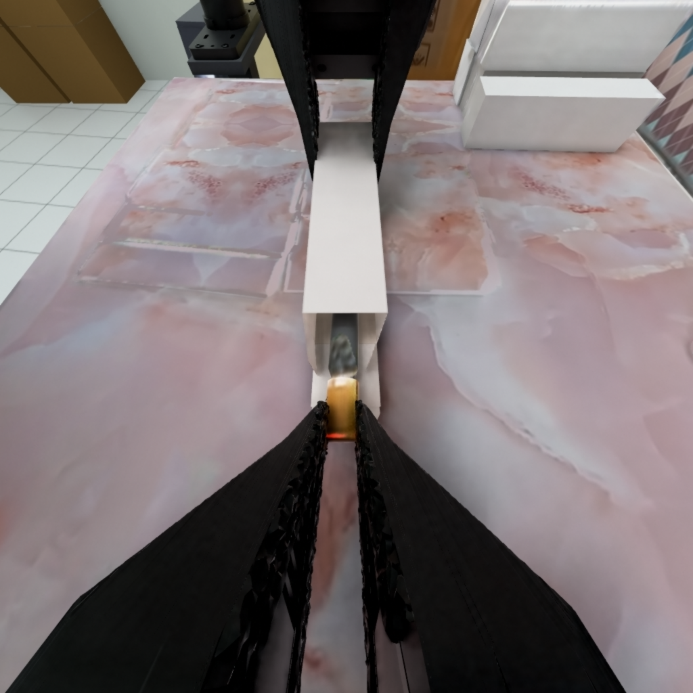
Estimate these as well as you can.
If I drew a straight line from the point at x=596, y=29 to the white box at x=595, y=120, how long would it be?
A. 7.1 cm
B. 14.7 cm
A
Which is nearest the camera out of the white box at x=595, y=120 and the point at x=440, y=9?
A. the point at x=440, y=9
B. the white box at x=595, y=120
B
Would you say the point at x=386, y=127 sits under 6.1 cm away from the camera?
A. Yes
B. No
B
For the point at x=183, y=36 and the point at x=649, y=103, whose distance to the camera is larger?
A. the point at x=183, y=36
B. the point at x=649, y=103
A
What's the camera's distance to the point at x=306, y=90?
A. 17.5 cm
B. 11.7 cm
B
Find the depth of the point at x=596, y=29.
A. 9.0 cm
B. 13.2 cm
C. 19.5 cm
C
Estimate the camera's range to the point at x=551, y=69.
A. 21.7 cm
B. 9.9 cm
A
